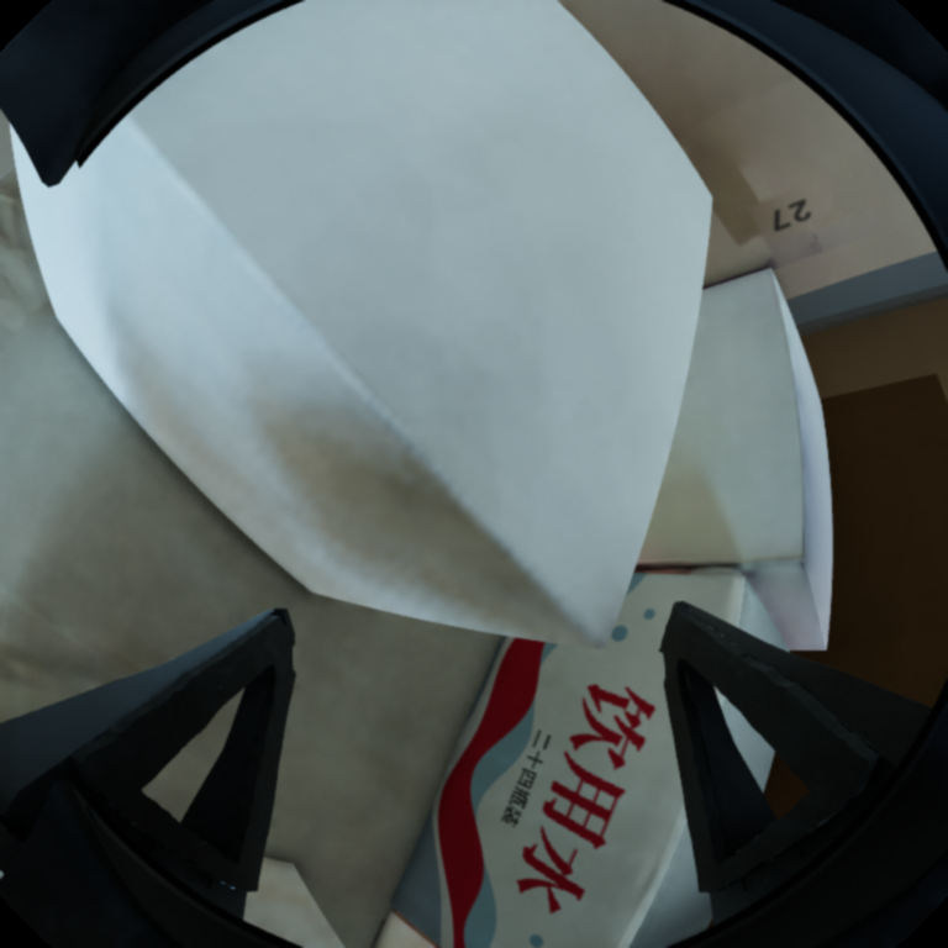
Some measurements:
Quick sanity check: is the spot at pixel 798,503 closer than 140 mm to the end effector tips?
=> nope
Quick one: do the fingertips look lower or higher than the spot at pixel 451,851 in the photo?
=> higher
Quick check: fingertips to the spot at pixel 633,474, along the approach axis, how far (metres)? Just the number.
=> 0.023
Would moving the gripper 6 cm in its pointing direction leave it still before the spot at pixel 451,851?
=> nope
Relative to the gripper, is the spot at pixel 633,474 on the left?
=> nope
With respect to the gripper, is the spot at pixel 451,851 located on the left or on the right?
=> left
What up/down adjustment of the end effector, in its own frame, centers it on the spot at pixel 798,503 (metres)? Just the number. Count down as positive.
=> 0.041
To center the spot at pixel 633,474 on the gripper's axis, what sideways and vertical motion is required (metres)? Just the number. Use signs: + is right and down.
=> (0.039, -0.031)
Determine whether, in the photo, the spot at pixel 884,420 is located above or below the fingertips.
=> above
